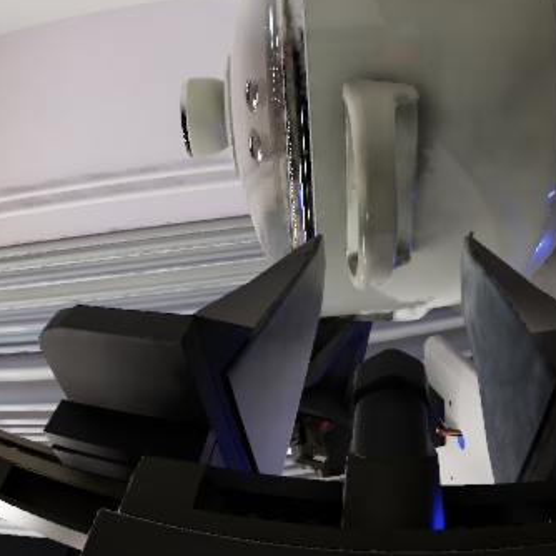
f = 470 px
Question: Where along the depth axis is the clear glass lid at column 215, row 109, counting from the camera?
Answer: 237 millimeters

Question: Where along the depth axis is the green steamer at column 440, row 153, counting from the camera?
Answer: 149 millimeters

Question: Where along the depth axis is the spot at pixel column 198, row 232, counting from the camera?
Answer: 1422 millimeters

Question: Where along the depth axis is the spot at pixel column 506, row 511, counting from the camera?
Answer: 49 millimeters

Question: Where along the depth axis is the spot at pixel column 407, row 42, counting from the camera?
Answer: 136 millimeters

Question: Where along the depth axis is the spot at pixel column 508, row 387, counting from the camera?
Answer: 82 millimeters

